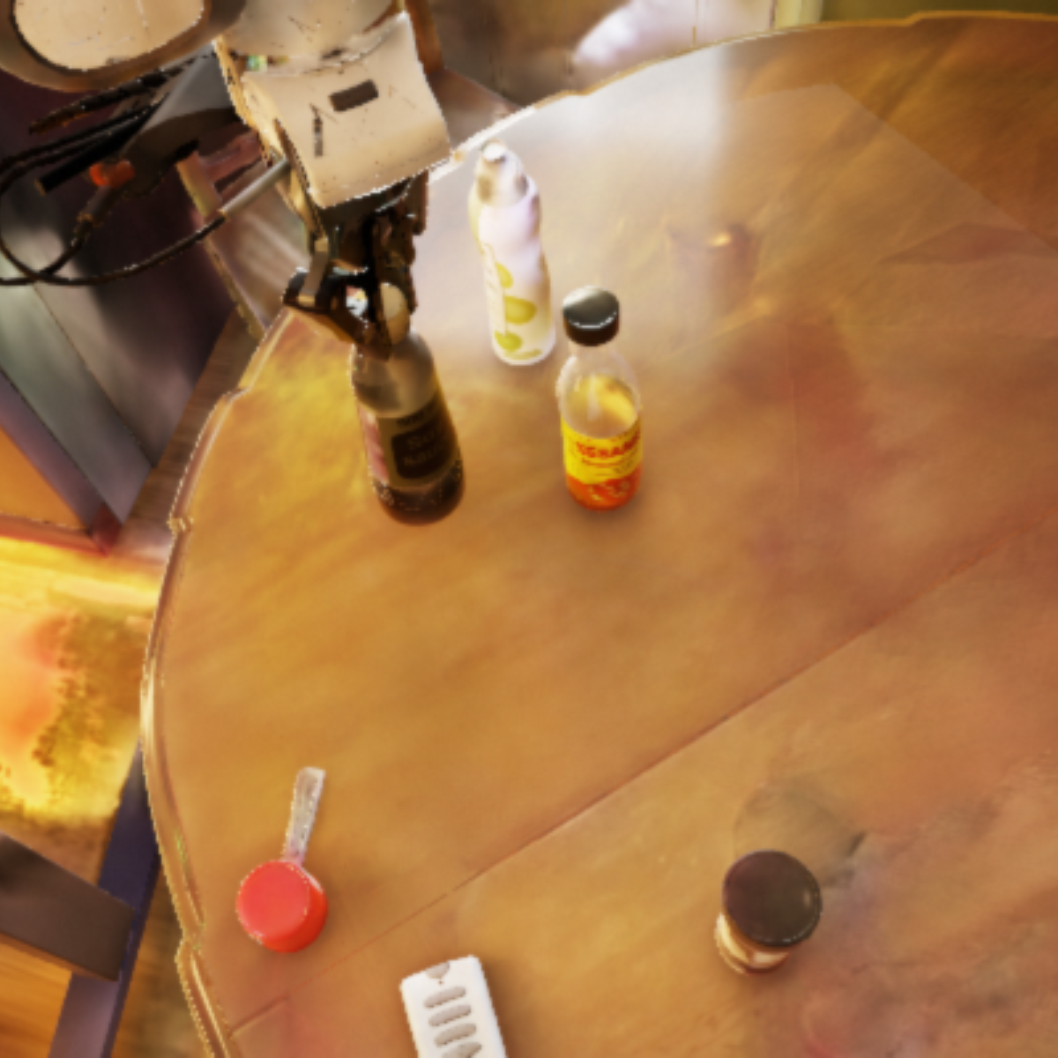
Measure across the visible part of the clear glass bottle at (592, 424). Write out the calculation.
Real span ≈ 5.5 cm
Endpoints: (560, 427), (642, 421)
Span in the image = √((642 − 560)² + (427 − 421)²) = 82 px
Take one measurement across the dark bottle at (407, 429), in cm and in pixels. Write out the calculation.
Real span ≈ 6.1 cm
Endpoints: (362, 441), (451, 419)
Span in the image = √((451 − 362)² + (441 − 419)²) = 92 px
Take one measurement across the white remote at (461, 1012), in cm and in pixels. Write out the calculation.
Real span ≈ 5.0 cm
Endpoints: (410, 1028), (491, 1004)
Span in the image = √((491 − 410)² + (1028 − 1004)²) = 84 px
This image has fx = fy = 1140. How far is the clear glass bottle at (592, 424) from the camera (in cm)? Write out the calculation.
Depth = focal length × real span / span in the image = 1140 × 5.5 / 82 = 76.5 cm
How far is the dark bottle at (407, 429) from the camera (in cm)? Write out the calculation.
Depth = focal length × real span / span in the image = 1140 × 6.1 / 92 = 75.6 cm
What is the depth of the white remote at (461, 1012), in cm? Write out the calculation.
Depth = focal length × real span / span in the image = 1140 × 5.0 / 84 = 67.9 cm
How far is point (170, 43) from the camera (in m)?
0.44
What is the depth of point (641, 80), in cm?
108.4
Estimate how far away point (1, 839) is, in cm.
110.3
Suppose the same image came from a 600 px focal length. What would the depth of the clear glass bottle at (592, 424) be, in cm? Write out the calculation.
Depth = focal length × real span / span in the image = 600 × 5.5 / 82 = 40.2 cm
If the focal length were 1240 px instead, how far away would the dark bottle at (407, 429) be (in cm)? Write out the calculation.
Depth = focal length × real span / span in the image = 1240 × 6.1 / 92 = 82.2 cm
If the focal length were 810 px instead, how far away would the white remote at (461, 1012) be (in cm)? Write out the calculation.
Depth = focal length × real span / span in the image = 810 × 5.0 / 84 = 48.2 cm
